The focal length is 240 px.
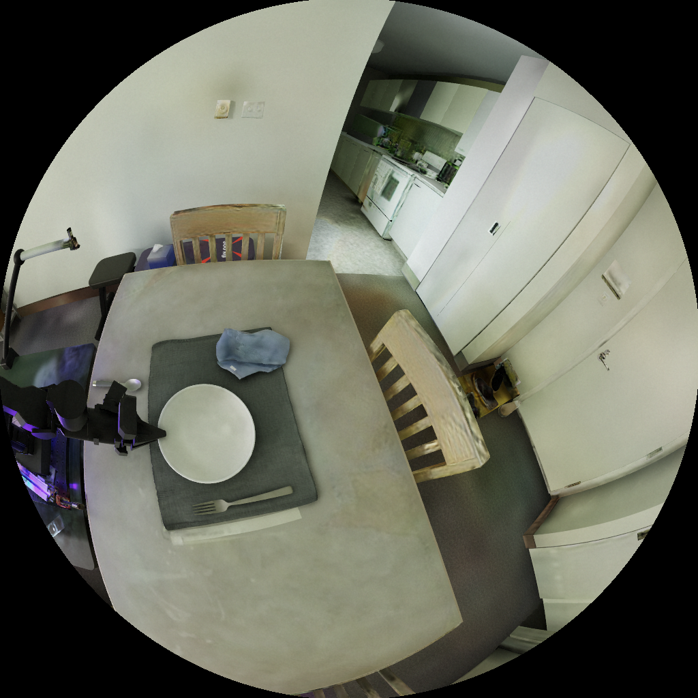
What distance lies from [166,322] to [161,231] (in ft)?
3.882

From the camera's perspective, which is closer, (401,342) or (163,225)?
(401,342)

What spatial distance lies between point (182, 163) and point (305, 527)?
1679 millimetres

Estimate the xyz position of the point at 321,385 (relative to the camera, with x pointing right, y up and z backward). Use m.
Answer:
(-0.064, -0.085, -0.558)

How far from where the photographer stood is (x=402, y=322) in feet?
1.929

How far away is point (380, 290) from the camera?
6.810 feet

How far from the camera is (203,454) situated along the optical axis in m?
0.363

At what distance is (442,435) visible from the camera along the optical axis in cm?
51.3

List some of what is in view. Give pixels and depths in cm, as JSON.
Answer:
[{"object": "silver fork", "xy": [224, 505], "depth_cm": 34.4}, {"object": "white plate", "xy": [224, 431], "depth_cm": 40.8}, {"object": "blue cloth napkin", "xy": [232, 348], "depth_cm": 49.6}, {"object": "wooden chair", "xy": [437, 400], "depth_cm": 53.2}]

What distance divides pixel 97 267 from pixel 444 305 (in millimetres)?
2580

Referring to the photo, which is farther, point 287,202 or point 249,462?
point 287,202

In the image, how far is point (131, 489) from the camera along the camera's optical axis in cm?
28.3

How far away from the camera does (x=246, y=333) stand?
1.669 ft

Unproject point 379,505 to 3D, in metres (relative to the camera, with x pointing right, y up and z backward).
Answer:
(0.064, -0.329, -0.434)

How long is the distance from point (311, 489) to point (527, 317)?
1.616 m

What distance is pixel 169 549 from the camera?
0.251 m

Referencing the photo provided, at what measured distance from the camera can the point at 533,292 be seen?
115.8 centimetres
